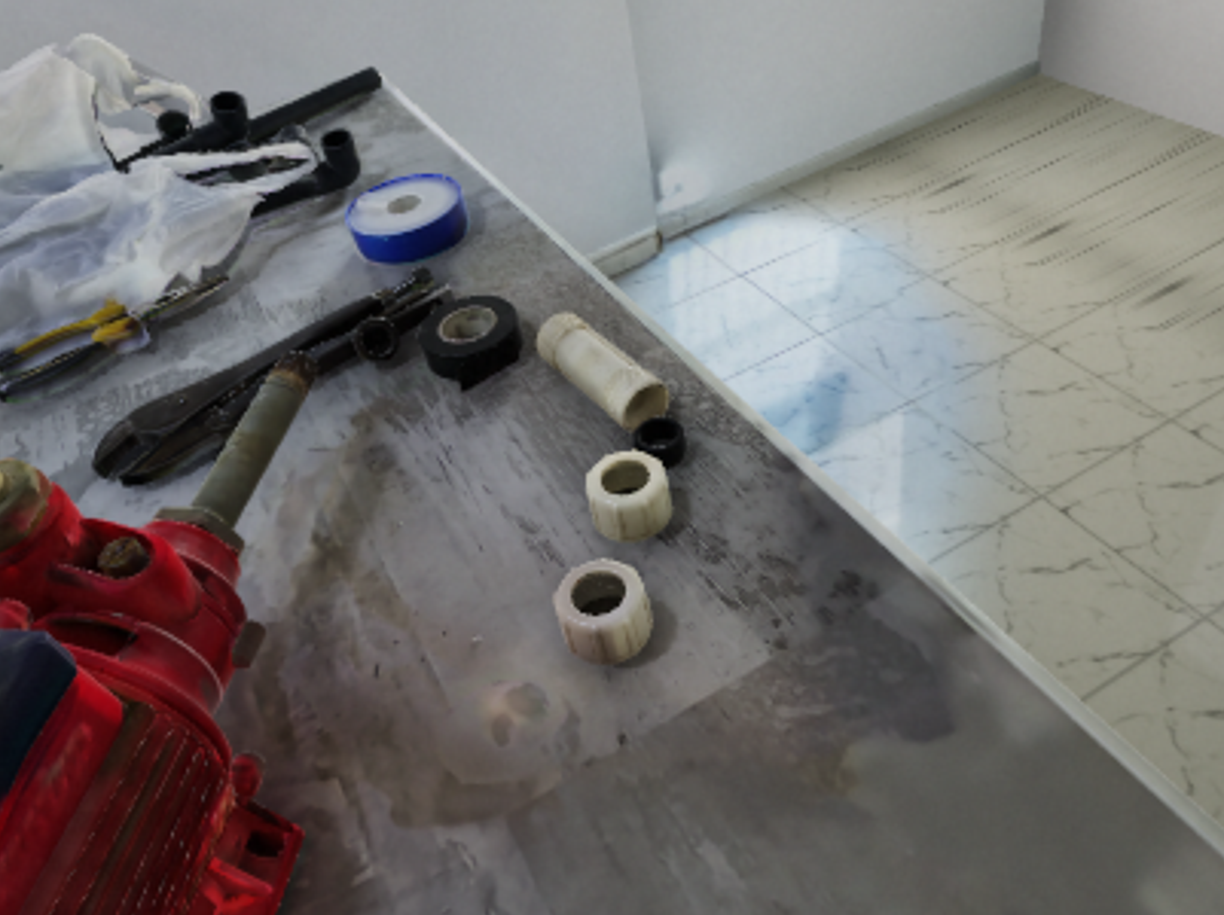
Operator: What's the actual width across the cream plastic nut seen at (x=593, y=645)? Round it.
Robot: 0.04 m, roughly.
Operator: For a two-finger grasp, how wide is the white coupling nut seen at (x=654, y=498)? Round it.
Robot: Roughly 0.04 m.
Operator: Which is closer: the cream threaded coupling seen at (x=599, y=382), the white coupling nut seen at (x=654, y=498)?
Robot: Should be the white coupling nut.
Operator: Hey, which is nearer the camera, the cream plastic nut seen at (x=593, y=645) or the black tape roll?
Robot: The nearer one is the cream plastic nut.
